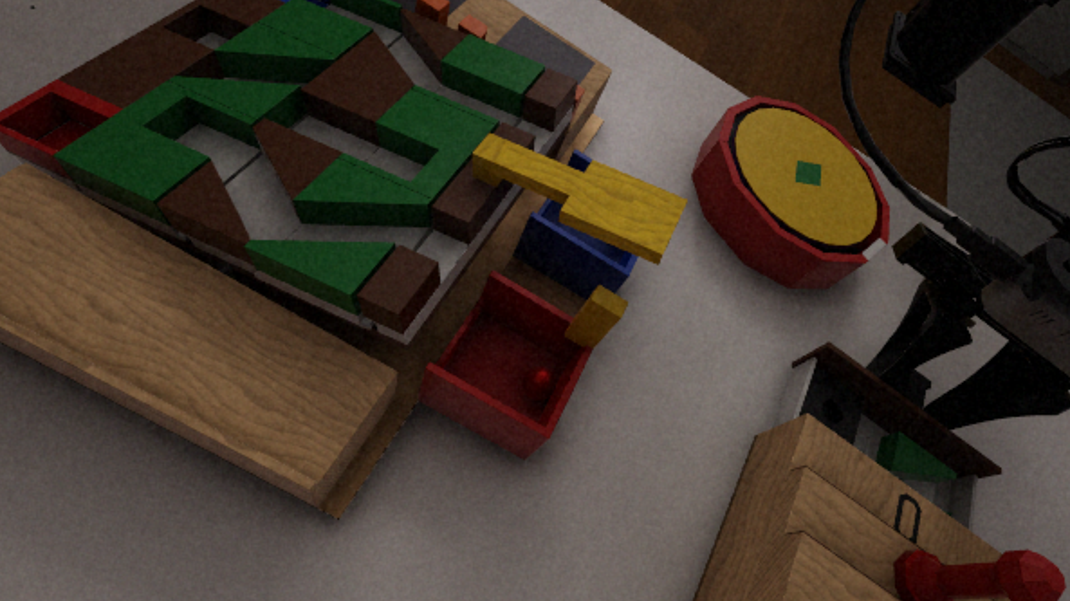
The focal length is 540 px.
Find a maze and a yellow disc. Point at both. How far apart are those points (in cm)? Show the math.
Maze: at (138, 302), depth ≈ 20.9 cm
Yellow disc: at (839, 199), depth ≈ 40.2 cm
Offset across the image ≈ 37.8 cm
Depth offset = 40.2 - 20.9 = 19.3 cm
Straight-line distance = sqrt(offset across the image^2 + depth offset^2) = sqrt(37.8^2 + 19.3^2) = 42.4 cm
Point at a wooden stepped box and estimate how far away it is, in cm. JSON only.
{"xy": [830, 538], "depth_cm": 25.3}
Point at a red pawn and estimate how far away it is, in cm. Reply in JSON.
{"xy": [1007, 578], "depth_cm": 21.4}
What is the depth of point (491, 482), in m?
0.270
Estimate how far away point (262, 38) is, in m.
0.265
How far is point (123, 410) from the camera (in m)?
0.229
